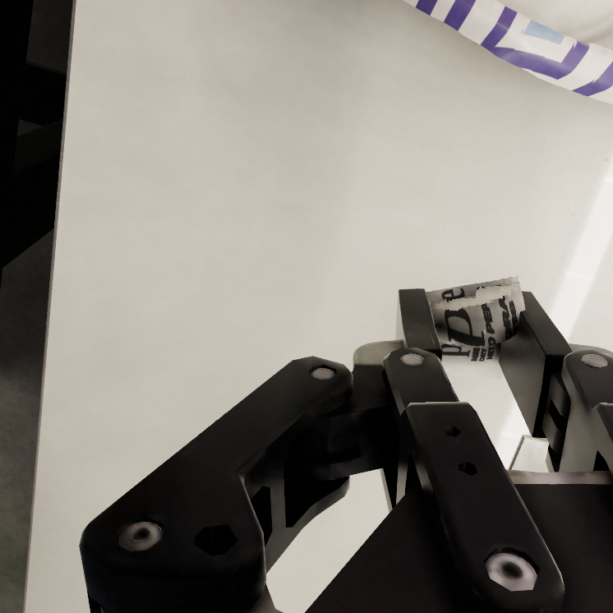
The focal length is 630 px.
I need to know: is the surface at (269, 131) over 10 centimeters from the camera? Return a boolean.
True

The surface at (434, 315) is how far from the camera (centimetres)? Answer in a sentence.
The depth is 16.0 centimeters.

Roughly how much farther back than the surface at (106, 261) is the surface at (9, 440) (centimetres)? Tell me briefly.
by 109.3 centimeters

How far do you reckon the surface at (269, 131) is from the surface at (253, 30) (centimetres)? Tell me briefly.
3.3 centimeters or so.

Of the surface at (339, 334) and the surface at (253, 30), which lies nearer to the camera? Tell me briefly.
Looks like the surface at (253, 30).

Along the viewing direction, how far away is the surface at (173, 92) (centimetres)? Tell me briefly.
21.8 centimeters from the camera.

